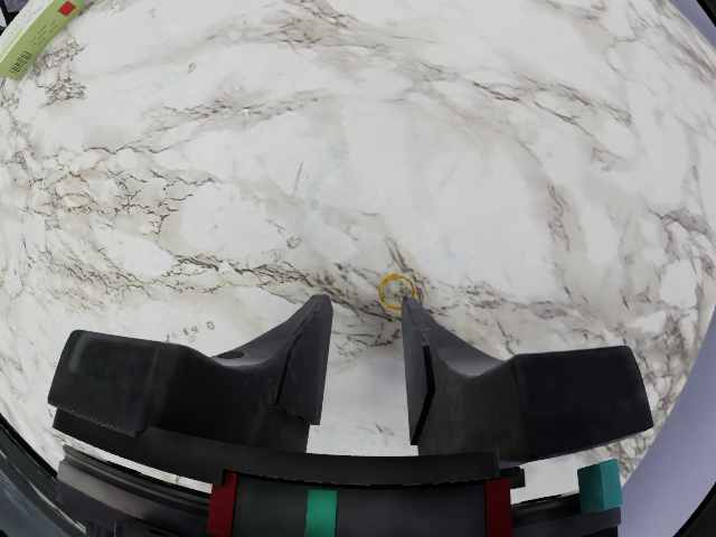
How far away does pixel (x=507, y=191) sit from the point where this was shot? Round it. Answer: 0.17 m
depth from camera for pixel (x=602, y=177)
Round it. Answer: 0.17 m
How much further from the lens than pixel (x=294, y=333) is pixel (x=535, y=69)? Round it. Answer: 0.07 m
Estimate the camera's range to pixel (x=335, y=220). Round it. Answer: 0.18 m
How far from the camera would you say pixel (x=336, y=341) is? Round it. Answer: 0.18 m
Say how far pixel (x=535, y=69) is from pixel (x=602, y=177). Round it. Answer: 0.08 m
